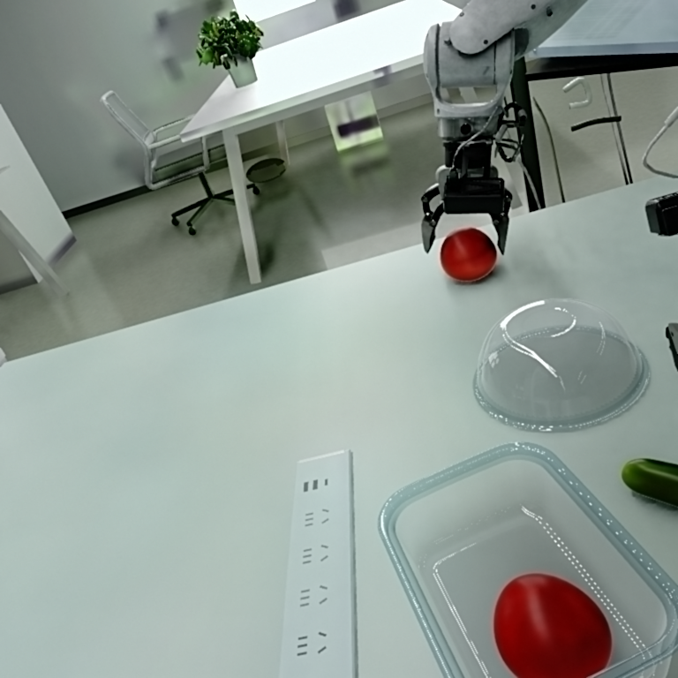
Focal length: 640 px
- Estimate how far from the lens the red tomato located at [478, 251] is.
- approximately 83.7 cm
- Work out how far the green cucumber located at [633, 473] is from the camera's viewpoint.
- approximately 49.4 cm
- Tell me the distance from the viewpoint to the clear round glass bowl located at [528, 379].
- approximately 59.2 cm
